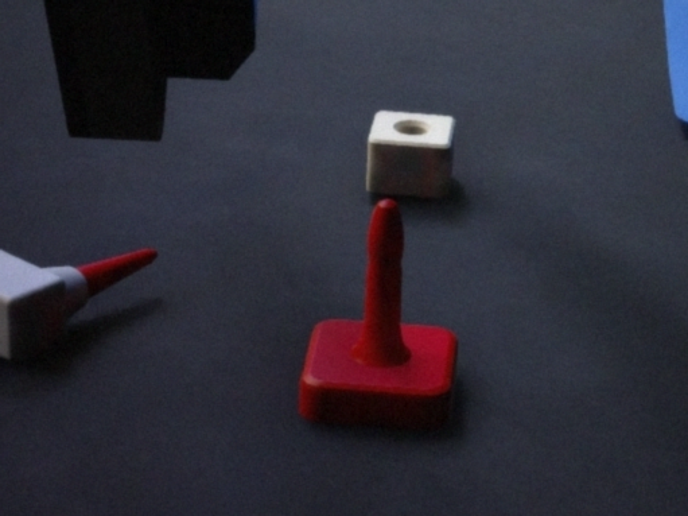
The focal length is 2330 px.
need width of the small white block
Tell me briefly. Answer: Probably around 0.7 in.
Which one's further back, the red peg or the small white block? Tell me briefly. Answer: I think the small white block.
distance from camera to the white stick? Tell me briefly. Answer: Around 15.8 in.
